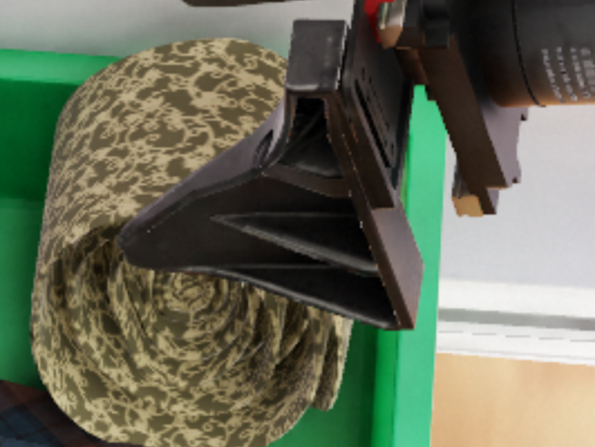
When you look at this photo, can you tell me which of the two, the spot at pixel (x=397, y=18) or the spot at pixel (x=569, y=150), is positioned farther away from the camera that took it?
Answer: The spot at pixel (x=569, y=150).
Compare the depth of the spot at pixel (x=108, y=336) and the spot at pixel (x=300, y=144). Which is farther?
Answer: The spot at pixel (x=108, y=336).
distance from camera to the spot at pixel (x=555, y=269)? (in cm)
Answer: 148 cm.
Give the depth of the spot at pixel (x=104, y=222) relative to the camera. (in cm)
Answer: 132 cm.
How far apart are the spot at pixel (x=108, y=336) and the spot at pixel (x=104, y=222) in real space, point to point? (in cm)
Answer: 7 cm.
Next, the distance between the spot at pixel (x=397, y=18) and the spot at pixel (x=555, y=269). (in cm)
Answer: 35 cm.
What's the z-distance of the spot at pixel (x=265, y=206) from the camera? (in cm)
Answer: 120 cm.
